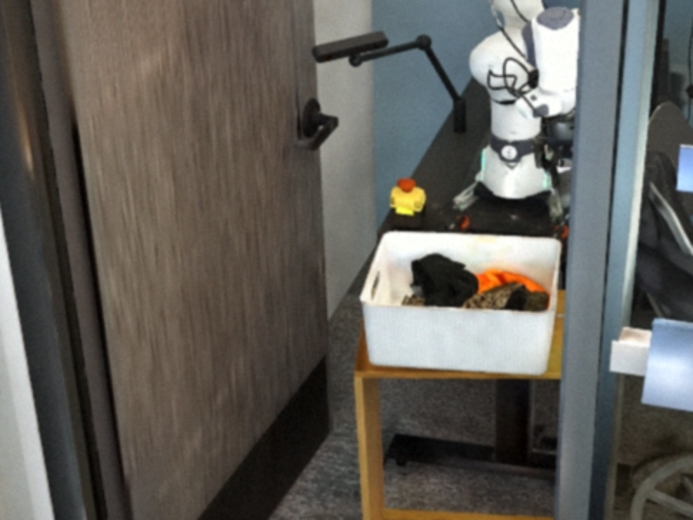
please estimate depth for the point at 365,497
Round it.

Roughly 3.2 metres.

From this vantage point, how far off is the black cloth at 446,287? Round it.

Roughly 3.1 metres.

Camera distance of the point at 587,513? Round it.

Roughly 2.4 metres.

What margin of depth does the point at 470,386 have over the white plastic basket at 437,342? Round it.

Roughly 1.1 metres.

